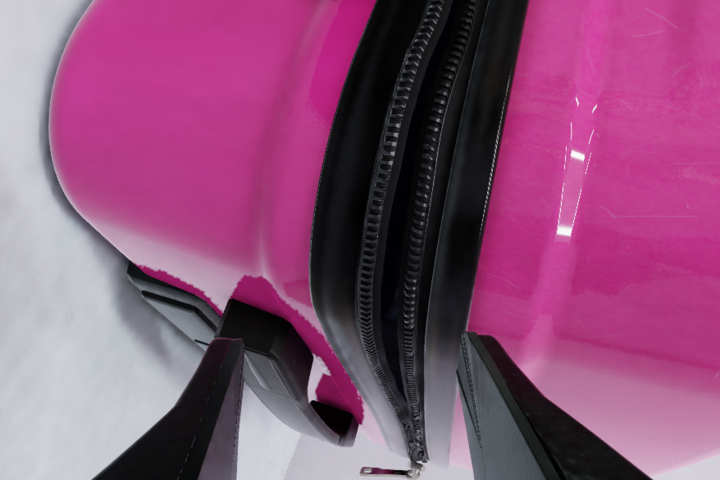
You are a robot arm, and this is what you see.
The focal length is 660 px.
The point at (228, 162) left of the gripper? yes
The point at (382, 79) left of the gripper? no
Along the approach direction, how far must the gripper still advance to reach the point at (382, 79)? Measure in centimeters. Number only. 4.4
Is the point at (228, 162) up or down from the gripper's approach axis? up
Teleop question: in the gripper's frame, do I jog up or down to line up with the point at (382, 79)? up
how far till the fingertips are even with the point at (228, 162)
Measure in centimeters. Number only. 5.8
